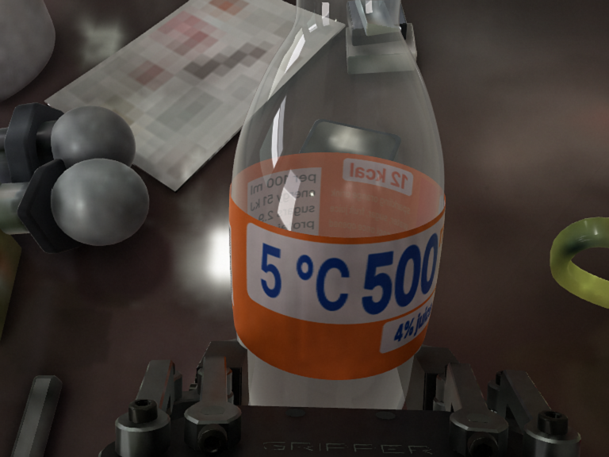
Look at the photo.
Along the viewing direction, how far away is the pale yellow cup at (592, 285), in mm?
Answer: Its depth is about 309mm.
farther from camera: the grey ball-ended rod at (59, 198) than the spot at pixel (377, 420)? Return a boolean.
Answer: True
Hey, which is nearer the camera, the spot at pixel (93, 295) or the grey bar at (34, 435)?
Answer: The grey bar at (34, 435) is closest.
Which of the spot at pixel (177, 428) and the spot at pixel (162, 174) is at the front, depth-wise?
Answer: The spot at pixel (177, 428), by the look of it.
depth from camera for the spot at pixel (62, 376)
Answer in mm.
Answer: The depth is 353mm.
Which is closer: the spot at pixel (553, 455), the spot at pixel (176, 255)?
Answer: Looks like the spot at pixel (553, 455).
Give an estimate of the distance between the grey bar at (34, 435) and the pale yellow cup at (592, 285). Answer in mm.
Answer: Somewhere around 299mm.
